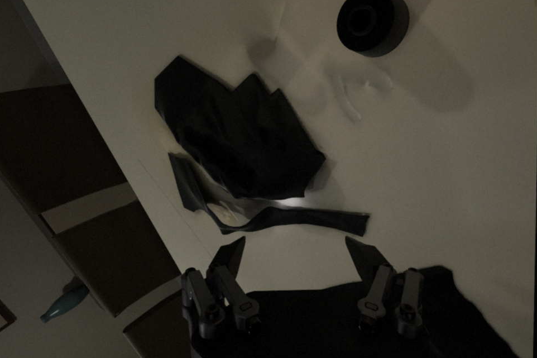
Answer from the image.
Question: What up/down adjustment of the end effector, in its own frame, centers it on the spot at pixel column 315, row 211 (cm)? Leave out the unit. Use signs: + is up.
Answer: -5.8

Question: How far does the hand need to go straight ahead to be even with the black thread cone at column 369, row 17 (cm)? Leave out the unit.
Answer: 1.0

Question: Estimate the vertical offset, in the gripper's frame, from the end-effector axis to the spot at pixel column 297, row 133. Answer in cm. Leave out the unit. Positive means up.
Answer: 10.0

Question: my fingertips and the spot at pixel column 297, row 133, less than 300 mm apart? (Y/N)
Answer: Y

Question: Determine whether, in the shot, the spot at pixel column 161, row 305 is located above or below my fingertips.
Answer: below

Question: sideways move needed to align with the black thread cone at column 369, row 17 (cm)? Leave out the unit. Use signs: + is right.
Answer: 6.6

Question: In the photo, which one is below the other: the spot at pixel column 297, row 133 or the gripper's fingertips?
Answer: the gripper's fingertips

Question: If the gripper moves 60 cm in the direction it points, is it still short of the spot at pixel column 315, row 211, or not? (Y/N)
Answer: N

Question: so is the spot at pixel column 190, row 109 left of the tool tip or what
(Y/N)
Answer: Y

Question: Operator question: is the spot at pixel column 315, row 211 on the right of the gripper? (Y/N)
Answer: Y

